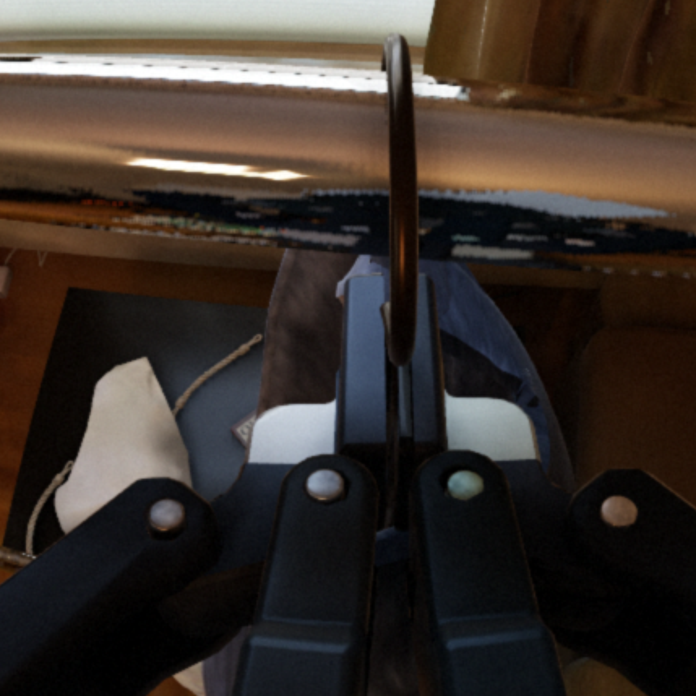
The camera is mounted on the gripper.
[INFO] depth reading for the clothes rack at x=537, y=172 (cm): 7.6
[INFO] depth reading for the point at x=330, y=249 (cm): 8.7
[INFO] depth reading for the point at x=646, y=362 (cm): 135.3
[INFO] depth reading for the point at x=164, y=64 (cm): 8.2
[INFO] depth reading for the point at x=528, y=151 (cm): 7.6
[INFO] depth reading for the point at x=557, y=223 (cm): 7.9
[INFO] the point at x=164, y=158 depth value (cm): 7.9
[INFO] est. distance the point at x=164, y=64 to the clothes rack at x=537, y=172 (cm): 4.6
